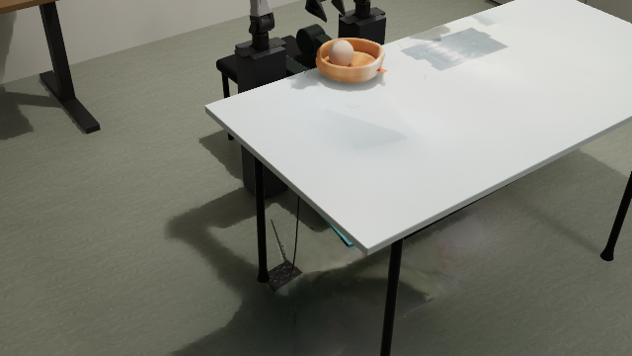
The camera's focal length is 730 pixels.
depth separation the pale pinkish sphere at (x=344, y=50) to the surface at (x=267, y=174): 0.69m
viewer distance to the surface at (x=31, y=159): 3.35m
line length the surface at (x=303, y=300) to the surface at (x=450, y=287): 0.55m
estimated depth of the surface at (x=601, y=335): 2.56m
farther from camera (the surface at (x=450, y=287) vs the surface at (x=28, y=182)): the surface at (x=28, y=182)
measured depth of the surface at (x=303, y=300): 2.68m
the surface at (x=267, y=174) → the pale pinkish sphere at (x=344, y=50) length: 0.85m
